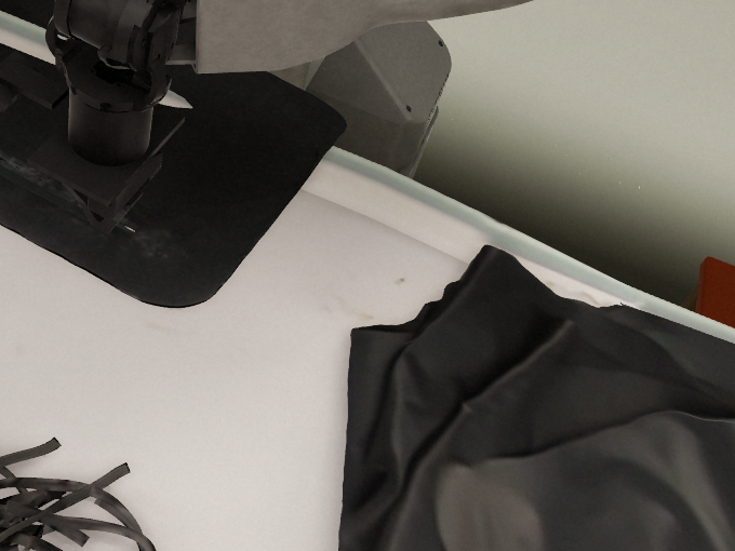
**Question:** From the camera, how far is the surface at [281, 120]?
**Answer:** 98.2 cm.

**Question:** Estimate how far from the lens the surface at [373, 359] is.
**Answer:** 82.3 cm.

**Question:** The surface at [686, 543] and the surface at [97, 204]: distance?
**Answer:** 47.6 cm.

